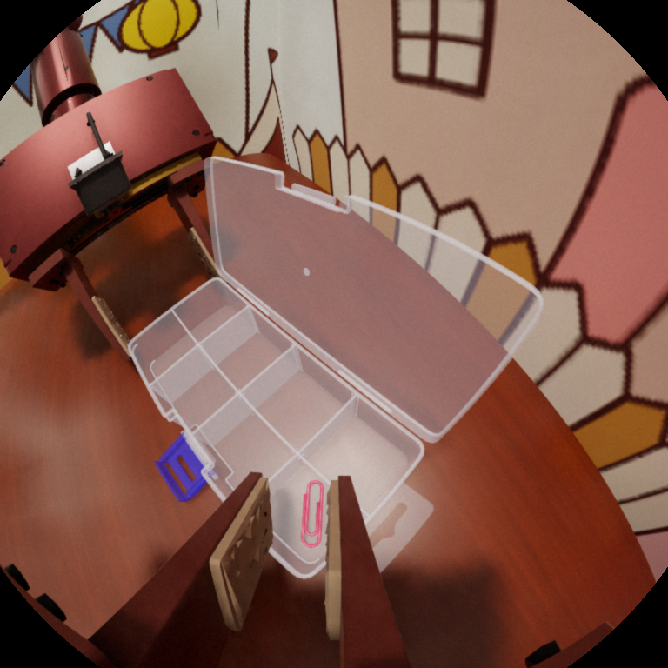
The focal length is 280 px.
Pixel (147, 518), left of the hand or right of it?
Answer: Left.
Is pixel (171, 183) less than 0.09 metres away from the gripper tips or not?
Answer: No.
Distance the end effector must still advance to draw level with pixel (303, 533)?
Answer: Approx. 19 millimetres.
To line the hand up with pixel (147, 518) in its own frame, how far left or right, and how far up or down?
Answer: Left: 76 millimetres, down: 32 millimetres.
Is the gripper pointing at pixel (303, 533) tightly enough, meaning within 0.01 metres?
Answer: No.
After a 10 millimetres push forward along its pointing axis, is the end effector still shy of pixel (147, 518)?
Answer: Yes.
